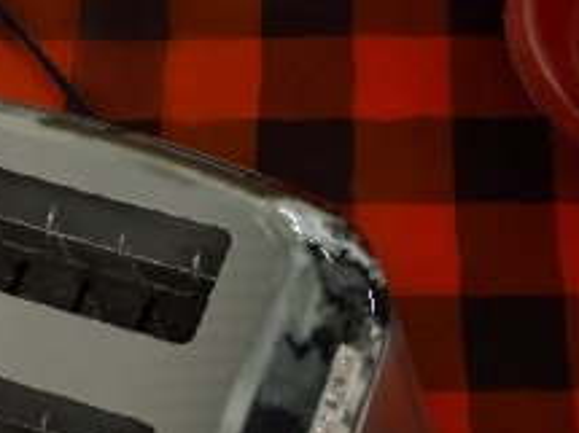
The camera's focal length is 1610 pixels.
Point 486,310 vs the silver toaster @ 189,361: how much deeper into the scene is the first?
203 mm
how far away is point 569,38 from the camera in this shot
664 mm
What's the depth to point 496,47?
683 mm
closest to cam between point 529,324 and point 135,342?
Point 135,342
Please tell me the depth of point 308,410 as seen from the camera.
424 mm
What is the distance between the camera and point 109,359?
427 mm
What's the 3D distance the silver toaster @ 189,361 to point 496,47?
303 mm
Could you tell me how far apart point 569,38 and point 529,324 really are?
124 mm
